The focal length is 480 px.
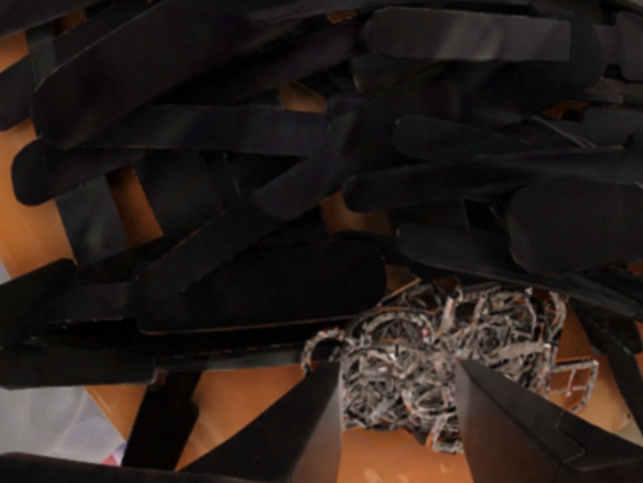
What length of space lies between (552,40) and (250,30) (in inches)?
2.46

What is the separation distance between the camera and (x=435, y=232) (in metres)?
0.110

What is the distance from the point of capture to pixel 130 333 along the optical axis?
0.132m

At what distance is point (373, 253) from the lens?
0.359ft

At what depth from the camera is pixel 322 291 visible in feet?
0.362

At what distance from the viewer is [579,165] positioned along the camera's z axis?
0.090 meters

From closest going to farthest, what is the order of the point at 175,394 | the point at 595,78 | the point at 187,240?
the point at 595,78
the point at 187,240
the point at 175,394

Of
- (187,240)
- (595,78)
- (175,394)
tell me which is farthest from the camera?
(175,394)

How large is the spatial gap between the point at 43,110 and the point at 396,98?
8.0cm

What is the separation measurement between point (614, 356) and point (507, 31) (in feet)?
0.324

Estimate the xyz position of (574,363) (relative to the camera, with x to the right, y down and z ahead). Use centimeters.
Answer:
(7.5, 3.5, 12.5)

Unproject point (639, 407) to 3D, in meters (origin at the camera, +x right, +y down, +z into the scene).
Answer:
(0.105, 0.053, 0.127)

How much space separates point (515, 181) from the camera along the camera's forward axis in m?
0.093

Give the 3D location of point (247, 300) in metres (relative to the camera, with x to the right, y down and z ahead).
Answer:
(-0.018, 0.014, 0.112)

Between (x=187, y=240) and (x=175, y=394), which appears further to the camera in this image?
(x=175, y=394)

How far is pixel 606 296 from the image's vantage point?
101mm

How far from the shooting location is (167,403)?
13.8 cm

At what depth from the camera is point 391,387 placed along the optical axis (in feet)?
0.400

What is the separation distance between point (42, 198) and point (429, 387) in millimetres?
120

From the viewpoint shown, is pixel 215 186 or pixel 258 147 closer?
pixel 258 147

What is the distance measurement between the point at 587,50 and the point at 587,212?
0.118 ft

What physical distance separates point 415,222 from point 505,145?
0.029 meters
